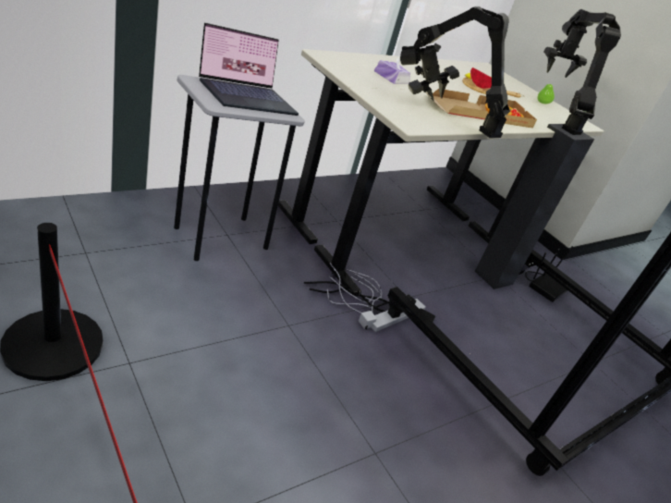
What depth would a depth sensor at the camera report for the power strip @ <370, 321>? Answer: ~2.25 m
What's the depth to the laptop @ <253, 67>? Answer: ~2.25 m
Please identify which of the point at <184, 430> and the point at <176, 333> is nearest the camera. Answer: the point at <184, 430>
Which is further off, the point at <427, 212> or the barrier post @ <75, 339>? Answer: the point at <427, 212>
Estimate the distance from the camera to the point at <148, 399>. Answer: ~1.75 m
please estimate depth for the point at <514, 496> Answer: ~1.81 m
How far away does the point at <494, 107> sit from the point where this was shot? Answer: ~2.00 m
